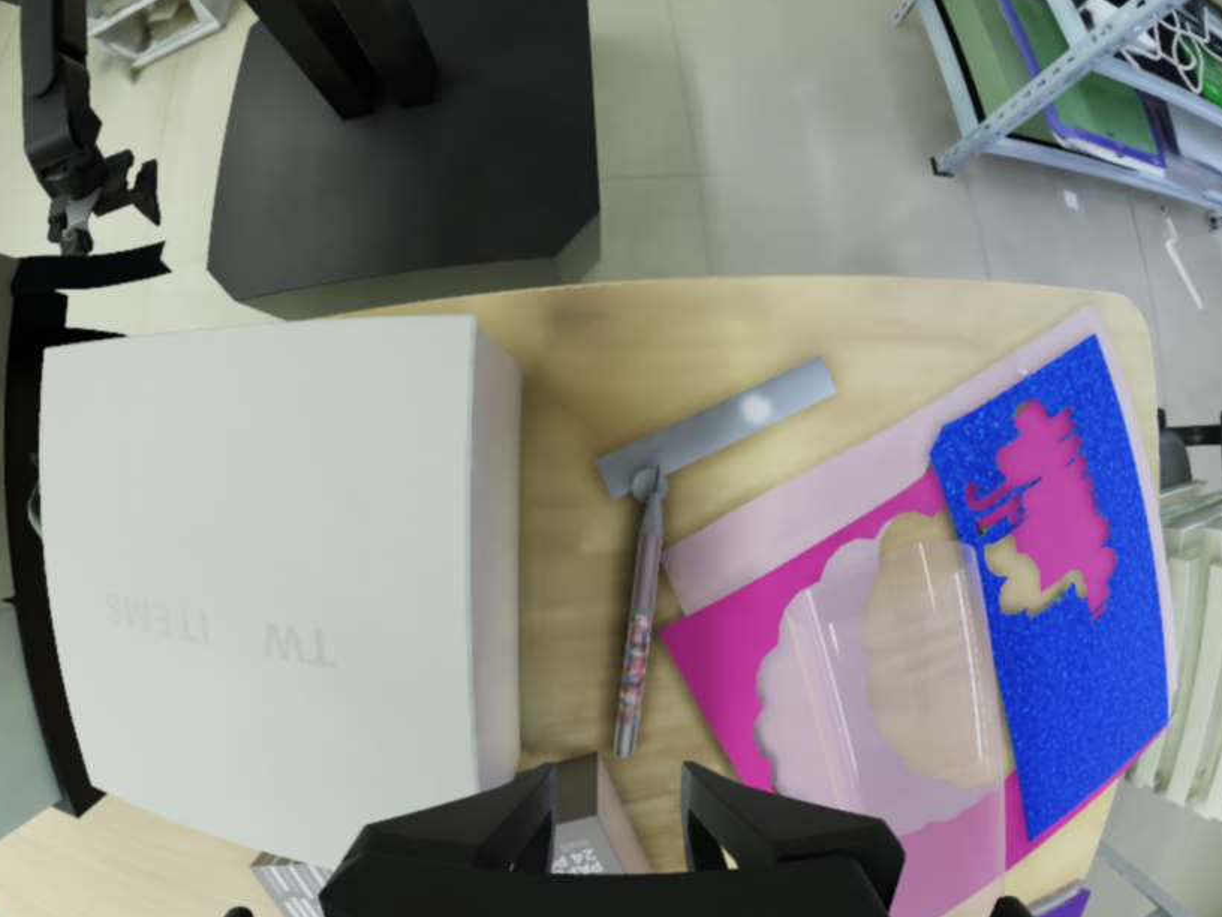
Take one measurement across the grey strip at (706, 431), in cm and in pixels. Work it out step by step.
Actual size ~ 11.6 cm
Edges: (603, 480), (829, 374)
Size in the image = sqrt((829 - 603)**2 + (480 - 374)**2) = 250 px
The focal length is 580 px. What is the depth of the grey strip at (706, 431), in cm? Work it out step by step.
Distance from the camera = focal length * actual size / size in the image = 580 * 11.6 / 250 = 26.9 cm
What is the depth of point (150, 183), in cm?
44.1
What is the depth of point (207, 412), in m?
0.15
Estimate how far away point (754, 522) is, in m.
0.26
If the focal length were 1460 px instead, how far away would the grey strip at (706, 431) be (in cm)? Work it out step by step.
Distance from the camera = focal length * actual size / size in the image = 1460 * 11.6 / 250 = 67.7 cm
